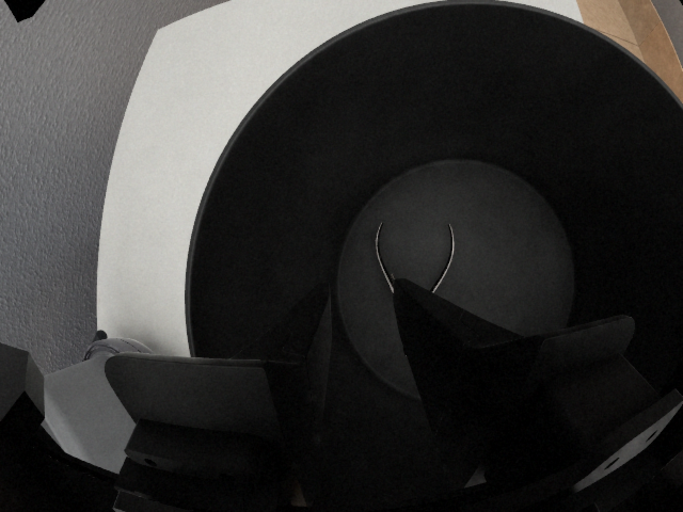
Between the spot at pixel 371,118 and the spot at pixel 304,262, which is further from where the shot was taken?
The spot at pixel 304,262.
Tell me how far into the scene the spot at pixel 510,58 sits, measured from the camera. Give it in centimeters. No need to be exact. Spell it out.
Nine centimetres.
Give the depth of the spot at pixel 164,41 relative to the camera. Give it in centimeters. No need to be exact. Spell it out.
Thirty-one centimetres.
Give the depth of the spot at pixel 367,1 relative to the camera. Give it in centimeters. No need to be exact. Spell it out.
Twenty-three centimetres.
Figure out the depth difference between the spot at pixel 27,287 and the closer spot at pixel 580,216
Give it in centimeters. No need to be exact. Spell it out.
Eleven centimetres.
Kindly provide the distance between the spot at pixel 580,216 and the spot at pixel 164,41. Give it in centimeters. No need to be exact. Spell it out.
Fifty-four centimetres.
